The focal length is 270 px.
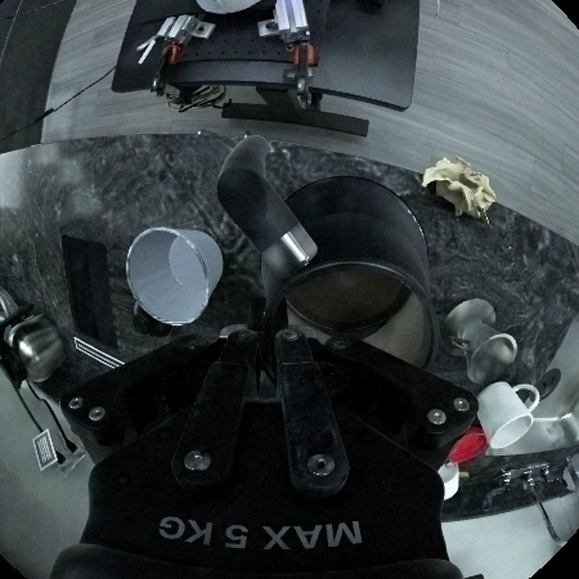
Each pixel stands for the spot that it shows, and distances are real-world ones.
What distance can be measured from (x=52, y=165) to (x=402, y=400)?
613 millimetres

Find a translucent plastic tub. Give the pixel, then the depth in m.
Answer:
[192,261], 0.350 m

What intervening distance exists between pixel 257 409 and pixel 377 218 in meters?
0.127

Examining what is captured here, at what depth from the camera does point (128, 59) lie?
346mm

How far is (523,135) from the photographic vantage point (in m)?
0.793

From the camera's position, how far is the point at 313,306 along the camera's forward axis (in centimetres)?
25.0

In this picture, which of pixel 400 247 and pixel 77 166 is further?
pixel 77 166

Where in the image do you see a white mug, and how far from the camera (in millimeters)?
[508,425], 309 millimeters

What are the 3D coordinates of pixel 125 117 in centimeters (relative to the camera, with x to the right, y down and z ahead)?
(-89.3, -93.8, 106.8)

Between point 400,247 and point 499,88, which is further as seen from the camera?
point 499,88

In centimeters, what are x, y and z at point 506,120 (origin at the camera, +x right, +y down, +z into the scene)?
(103.0, -77.0, 79.0)

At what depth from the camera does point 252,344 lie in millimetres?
94

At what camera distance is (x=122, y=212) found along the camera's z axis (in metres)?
0.343

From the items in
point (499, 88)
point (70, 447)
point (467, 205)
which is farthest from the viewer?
point (499, 88)

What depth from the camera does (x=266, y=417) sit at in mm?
65

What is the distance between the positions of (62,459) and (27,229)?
0.527 metres

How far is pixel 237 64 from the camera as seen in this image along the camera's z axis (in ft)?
1.124

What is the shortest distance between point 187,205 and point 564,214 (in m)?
1.727

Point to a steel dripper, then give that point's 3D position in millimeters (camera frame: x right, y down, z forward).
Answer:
[493,358], at (266, 92, 274)

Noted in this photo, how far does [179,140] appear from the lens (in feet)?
0.959
